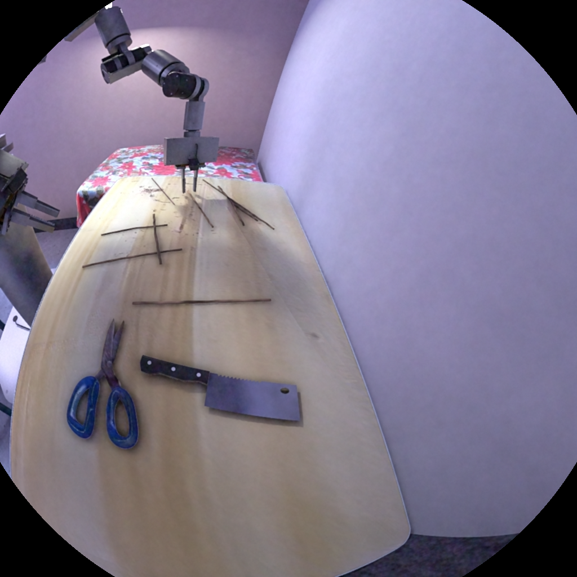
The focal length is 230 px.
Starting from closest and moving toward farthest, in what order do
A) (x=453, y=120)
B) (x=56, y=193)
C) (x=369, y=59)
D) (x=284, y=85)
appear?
1. (x=453, y=120)
2. (x=369, y=59)
3. (x=284, y=85)
4. (x=56, y=193)

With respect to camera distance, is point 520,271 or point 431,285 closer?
point 520,271

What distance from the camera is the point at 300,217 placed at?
67.0cm

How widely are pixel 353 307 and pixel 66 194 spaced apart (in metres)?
1.94

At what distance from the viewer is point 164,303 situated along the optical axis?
34.6 centimetres

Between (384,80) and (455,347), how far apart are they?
473mm

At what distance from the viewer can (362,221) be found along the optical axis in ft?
1.30

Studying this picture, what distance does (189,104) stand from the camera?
16.15 inches

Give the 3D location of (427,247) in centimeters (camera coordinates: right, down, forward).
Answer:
(18.3, -5.4, 26.5)

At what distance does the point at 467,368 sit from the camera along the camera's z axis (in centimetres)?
19.7

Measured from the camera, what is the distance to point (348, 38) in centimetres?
35.6

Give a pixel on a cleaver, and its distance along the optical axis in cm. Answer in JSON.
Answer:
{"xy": [287, 407], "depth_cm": 29.1}

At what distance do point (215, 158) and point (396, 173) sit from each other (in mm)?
480

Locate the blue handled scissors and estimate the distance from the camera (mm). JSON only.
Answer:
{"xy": [109, 343], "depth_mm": 265}

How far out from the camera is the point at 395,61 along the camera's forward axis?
0.815 ft

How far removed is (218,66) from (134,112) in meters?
0.55

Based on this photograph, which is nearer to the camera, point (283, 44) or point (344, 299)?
point (344, 299)

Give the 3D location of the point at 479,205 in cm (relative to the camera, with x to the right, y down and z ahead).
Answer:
(21.3, -9.3, 18.5)

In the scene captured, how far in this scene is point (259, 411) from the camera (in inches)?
10.91
